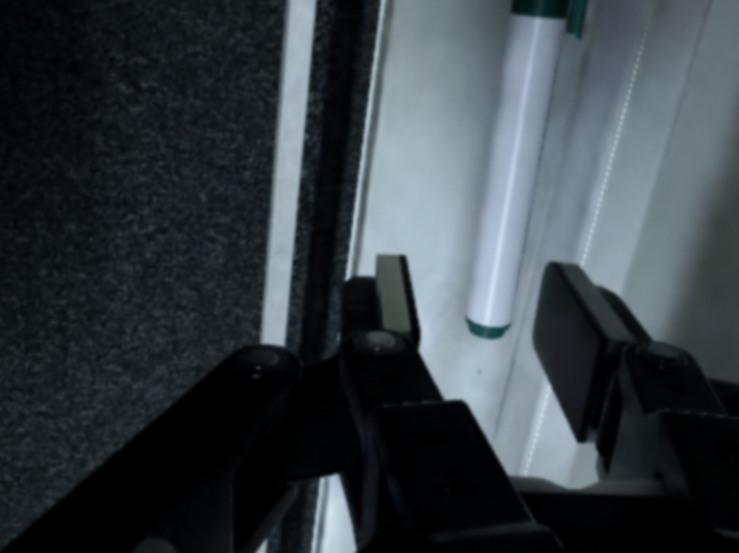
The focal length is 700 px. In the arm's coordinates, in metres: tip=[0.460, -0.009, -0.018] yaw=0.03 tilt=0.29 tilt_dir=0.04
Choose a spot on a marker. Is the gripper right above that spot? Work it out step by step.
Marker: pixel (531, 69)
Spot straight below the gripper: (362, 193)
Gap right in the picture ≈ 0.047 m
Gap up in the picture ≈ 0.042 m
Picture right, in the arm's axes = (cos(yaw), sin(yaw)) = (cos(0.03), sin(0.03)) = (1.000, 0.030)
Picture up, in the arm's axes = (-sin(yaw), cos(yaw)) = (-0.030, 1.000)
Move = gap right × picture right + gap up × picture up = 0.047 × (1.000, 0.030) + 0.042 × (-0.030, 1.000) = (0.046, 0.043) m
Goal = tip + move = (0.460, -0.009) + (0.046, 0.043) = (0.506, 0.034) m
Length of the move = √(0.046² + 0.043²) = 0.063 m
Lined up (within 0.02 m)? 0.063 ≥ 0.02, so no
